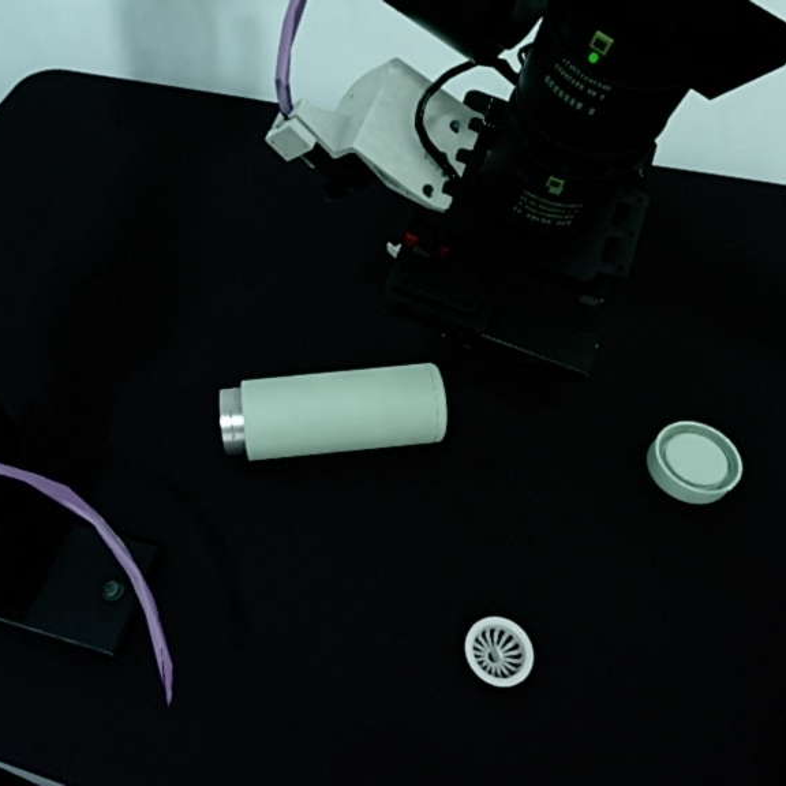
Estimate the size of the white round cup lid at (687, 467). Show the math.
Actual span ≈ 6.4 cm
Endpoints: (664, 491), (722, 433)
Apparent span = √((722 − 664)² + (491 − 433)²) = 82 px
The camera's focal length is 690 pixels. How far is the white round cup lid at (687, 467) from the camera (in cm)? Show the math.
Depth = focal length × actual span ÷ apparent span = 690 × 6.4 ÷ 82 = 53.9 cm
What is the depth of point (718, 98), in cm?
66.8
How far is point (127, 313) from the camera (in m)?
0.624
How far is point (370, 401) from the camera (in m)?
0.496
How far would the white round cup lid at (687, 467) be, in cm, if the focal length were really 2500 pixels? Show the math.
Depth = focal length × actual span ÷ apparent span = 2500 × 6.4 ÷ 82 = 195.1 cm
